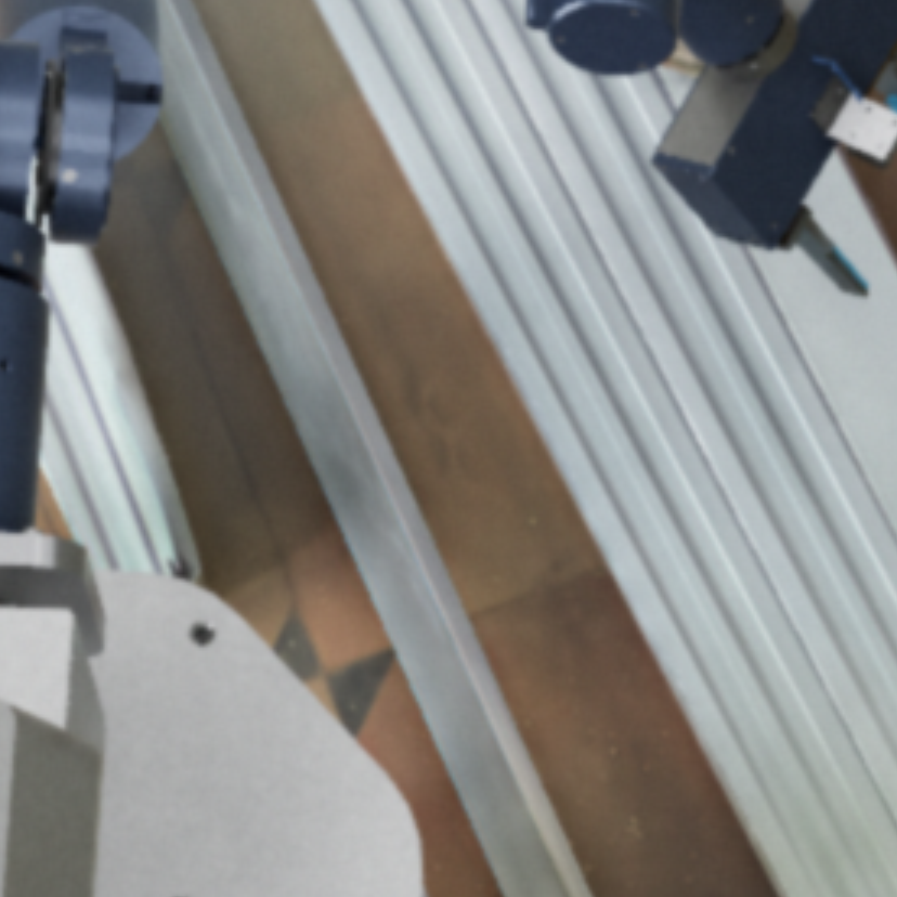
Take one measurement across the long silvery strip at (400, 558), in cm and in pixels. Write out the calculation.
Actual size: about 4.2 cm
Edge pixels: (363, 574), (435, 543)
Size in pixels = sqrt((435 - 363)^2 + (574 - 543)^2) = 78 px
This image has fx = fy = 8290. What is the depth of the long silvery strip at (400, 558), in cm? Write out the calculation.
Depth = focal length * actual size / size in pixels = 8290 * 4.2 / 78 = 446.4 cm
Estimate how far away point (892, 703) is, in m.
4.449
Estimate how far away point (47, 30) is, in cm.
395.7
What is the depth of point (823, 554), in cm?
447.1
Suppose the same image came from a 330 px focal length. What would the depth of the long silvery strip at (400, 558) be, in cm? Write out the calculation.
Depth = focal length * actual size / size in pixels = 330 * 4.2 / 78 = 17.8 cm
